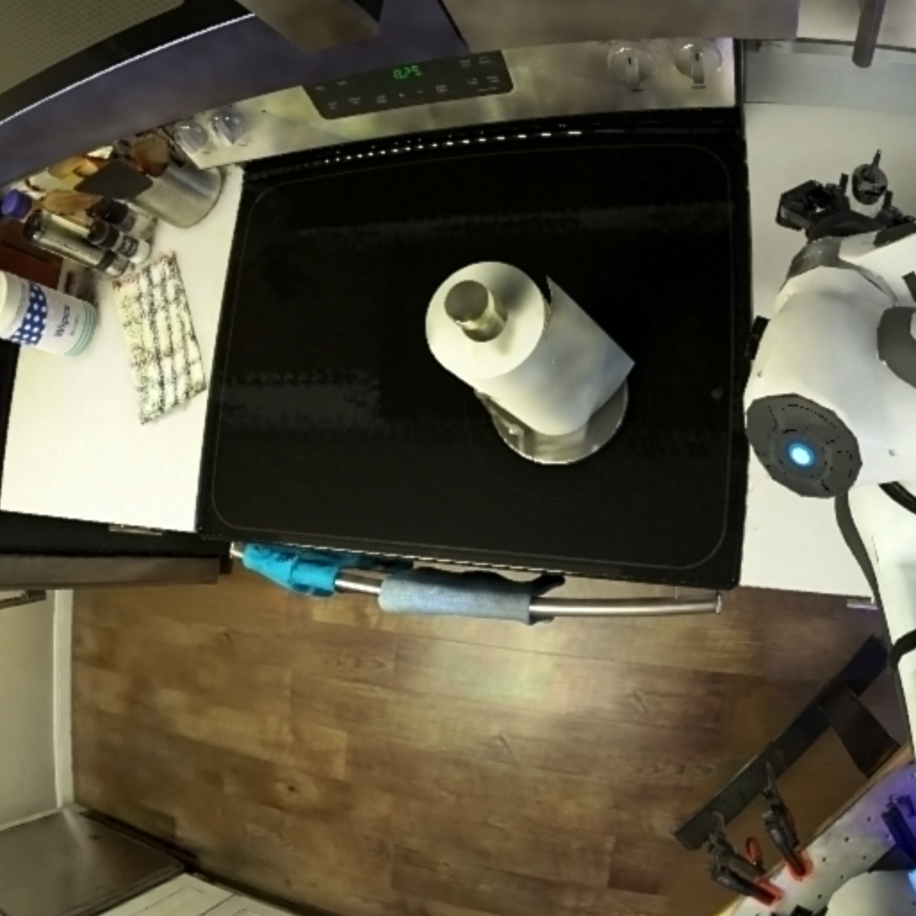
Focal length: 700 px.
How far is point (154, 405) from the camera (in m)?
1.047
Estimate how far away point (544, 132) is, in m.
0.823
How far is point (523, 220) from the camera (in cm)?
84.7
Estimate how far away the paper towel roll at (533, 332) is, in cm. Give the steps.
Physical size: about 11.2 cm
Endpoints: (477, 389), (569, 297)
Apparent size = sqrt((569 - 477)^2 + (389 - 297)^2) = 130 px
Distance from the camera = focal length * physical size / apparent size = 700 * 11.2 / 130 = 60.3 cm
